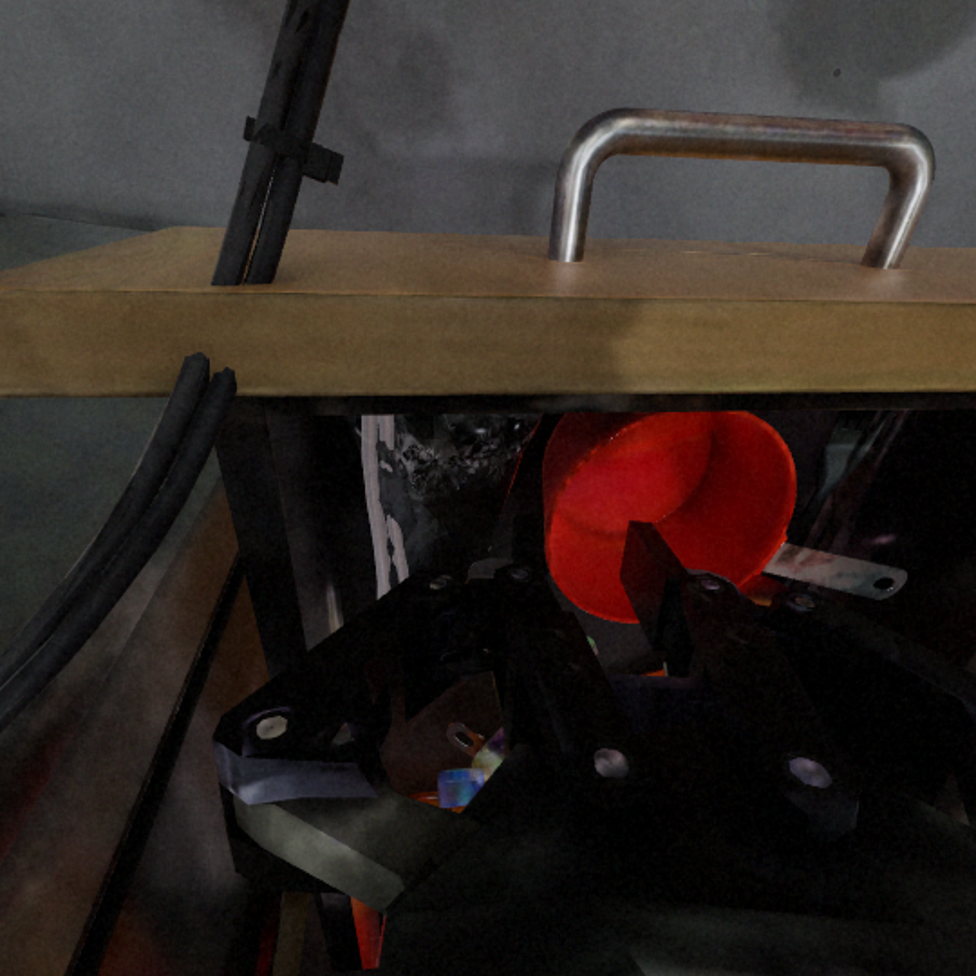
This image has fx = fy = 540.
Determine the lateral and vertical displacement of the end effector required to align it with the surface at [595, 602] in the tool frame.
right: 13mm; down: 38mm

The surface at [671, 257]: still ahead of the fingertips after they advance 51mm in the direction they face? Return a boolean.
false

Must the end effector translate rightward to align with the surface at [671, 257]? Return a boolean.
true

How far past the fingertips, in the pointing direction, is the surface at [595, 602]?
28mm

